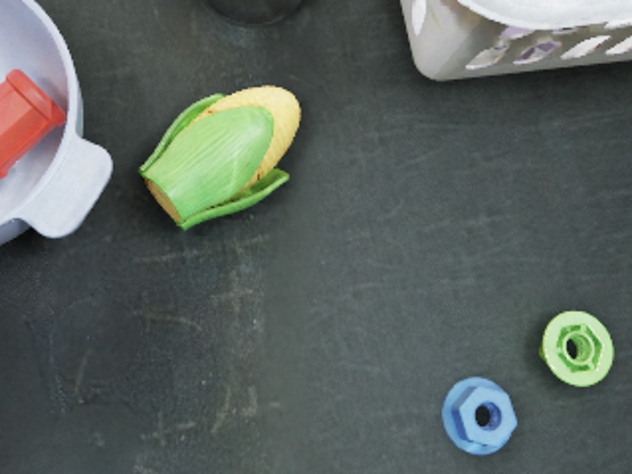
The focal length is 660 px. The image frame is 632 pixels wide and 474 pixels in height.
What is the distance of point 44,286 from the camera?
0.288 meters

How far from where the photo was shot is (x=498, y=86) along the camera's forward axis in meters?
0.347

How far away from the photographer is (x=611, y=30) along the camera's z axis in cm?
29.7

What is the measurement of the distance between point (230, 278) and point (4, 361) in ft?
0.336

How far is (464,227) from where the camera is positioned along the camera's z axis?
0.325 metres

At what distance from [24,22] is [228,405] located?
0.187 meters

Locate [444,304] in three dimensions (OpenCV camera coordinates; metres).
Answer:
(0.061, 0.032, 0.314)

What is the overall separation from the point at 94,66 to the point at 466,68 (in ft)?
0.589

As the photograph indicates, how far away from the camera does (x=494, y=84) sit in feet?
1.138

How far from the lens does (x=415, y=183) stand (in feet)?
1.072

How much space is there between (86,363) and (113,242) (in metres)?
0.055

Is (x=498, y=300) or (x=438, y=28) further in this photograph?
(x=498, y=300)

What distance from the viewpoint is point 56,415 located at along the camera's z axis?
10.88 inches

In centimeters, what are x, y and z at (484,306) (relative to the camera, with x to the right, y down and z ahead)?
(8.1, 3.3, 31.7)

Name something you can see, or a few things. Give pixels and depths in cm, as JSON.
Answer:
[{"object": "blue nut", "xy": [452, 421], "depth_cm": 29.9}, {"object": "gray metallic open cylinder", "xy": [236, 4], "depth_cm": 31.6}, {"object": "green nut", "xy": [587, 359], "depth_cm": 30.4}, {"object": "toy corn cob", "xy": [193, 177], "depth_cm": 26.9}]

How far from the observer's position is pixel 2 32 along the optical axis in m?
0.290

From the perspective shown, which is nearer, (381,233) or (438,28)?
(438,28)

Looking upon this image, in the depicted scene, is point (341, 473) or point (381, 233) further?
point (381, 233)
